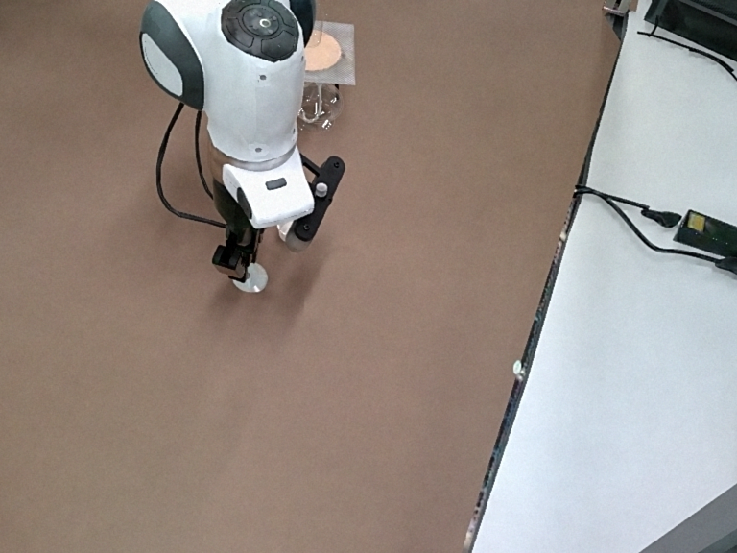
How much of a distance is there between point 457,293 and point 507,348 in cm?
9.5

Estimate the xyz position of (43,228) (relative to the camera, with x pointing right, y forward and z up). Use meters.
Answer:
(-0.406, 0.992, 0.061)

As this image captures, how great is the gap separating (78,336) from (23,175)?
0.264 meters

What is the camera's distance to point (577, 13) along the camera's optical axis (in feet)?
4.637

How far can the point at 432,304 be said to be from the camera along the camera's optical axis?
1010 millimetres

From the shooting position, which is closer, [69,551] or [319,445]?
[69,551]

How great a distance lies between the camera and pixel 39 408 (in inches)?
33.67

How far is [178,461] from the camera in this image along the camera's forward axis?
844mm

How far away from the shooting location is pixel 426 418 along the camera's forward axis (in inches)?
36.11

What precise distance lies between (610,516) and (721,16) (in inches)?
35.41

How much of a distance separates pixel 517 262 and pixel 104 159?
0.568 meters

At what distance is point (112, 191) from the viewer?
1.042 metres

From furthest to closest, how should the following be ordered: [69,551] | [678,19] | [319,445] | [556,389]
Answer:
[678,19]
[556,389]
[319,445]
[69,551]

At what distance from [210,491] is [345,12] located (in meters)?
0.832

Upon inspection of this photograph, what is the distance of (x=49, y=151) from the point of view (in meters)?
1.066

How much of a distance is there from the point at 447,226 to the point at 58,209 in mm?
507

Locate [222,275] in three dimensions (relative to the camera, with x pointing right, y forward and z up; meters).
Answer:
(-0.181, 0.990, 0.002)

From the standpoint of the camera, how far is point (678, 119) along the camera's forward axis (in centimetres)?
129.1

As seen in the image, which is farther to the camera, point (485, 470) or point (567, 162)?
point (567, 162)

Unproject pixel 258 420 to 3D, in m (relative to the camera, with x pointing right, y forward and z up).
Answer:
(-0.121, 0.885, -0.158)

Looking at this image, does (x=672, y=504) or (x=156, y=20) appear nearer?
(x=156, y=20)

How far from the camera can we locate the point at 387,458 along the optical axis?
882mm

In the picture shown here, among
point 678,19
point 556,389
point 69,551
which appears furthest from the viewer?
point 678,19
